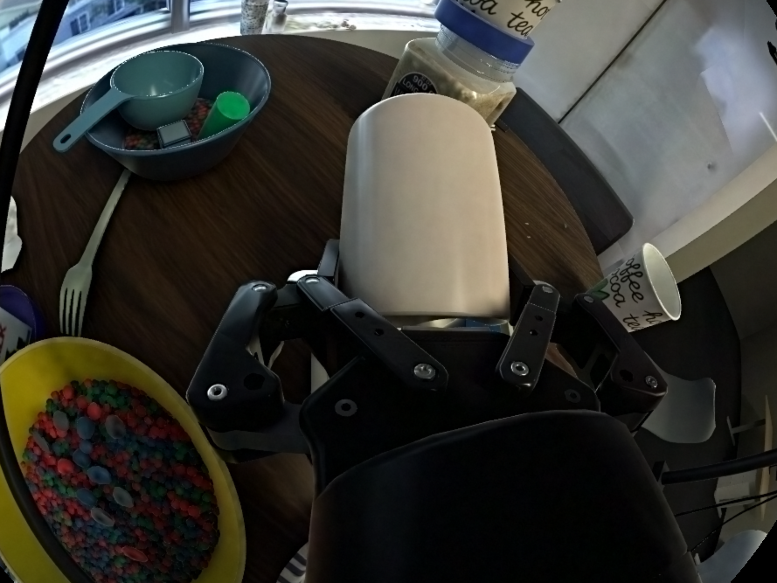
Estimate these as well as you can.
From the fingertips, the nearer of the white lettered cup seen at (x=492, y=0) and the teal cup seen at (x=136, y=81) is the white lettered cup.
